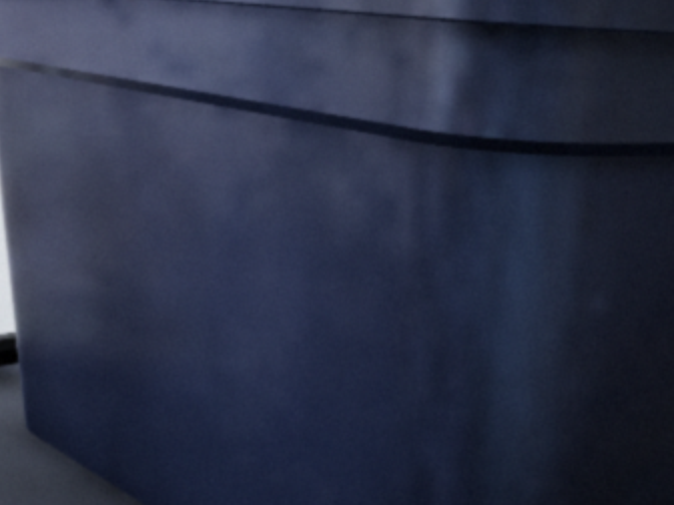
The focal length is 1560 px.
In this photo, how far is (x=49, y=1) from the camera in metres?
0.677

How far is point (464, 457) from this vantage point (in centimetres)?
50.2

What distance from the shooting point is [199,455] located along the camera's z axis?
62.9cm

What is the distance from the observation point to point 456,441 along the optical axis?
19.74 inches

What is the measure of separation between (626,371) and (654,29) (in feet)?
0.386

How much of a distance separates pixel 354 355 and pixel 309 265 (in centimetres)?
3.7

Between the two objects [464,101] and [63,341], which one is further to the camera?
[63,341]

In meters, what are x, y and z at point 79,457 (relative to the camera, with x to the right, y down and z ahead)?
(-0.119, 0.095, 0.726)

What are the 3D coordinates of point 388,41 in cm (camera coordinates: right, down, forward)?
(1.6, -6.6, 48.2)

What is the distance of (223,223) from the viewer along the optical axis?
0.587m

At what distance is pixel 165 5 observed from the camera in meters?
0.594

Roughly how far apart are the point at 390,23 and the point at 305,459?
0.169 m

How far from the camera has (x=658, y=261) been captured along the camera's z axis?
1.657 feet

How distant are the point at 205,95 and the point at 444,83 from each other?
13.8 cm

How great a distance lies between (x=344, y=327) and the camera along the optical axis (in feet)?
1.742

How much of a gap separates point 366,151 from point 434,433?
0.306ft

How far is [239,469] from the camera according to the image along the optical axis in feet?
1.981

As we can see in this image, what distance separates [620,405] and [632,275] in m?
0.046

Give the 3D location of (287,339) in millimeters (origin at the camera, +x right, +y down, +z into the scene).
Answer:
(-18, 31, 562)
